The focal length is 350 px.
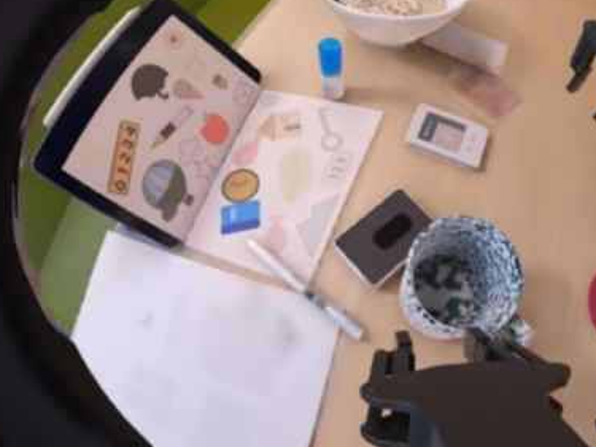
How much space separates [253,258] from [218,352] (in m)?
0.099

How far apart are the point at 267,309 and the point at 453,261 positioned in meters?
0.183

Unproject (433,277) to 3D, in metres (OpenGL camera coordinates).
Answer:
(0.125, -0.051, -0.310)

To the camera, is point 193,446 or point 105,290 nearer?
point 193,446

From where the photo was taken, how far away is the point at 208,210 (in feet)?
1.244

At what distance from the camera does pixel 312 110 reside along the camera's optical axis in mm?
409

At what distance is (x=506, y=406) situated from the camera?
0.094m

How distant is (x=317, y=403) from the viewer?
28.9cm

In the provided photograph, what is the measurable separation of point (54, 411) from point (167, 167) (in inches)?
14.84

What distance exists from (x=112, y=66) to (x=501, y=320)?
428 mm

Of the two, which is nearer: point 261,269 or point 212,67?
point 261,269

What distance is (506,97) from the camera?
377 millimetres

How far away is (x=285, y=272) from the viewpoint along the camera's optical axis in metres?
0.329

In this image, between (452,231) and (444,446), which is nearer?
(444,446)

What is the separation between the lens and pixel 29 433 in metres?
0.011

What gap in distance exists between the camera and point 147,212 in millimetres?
345

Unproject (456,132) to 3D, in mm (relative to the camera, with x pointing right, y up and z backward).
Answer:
(177, 103, -359)
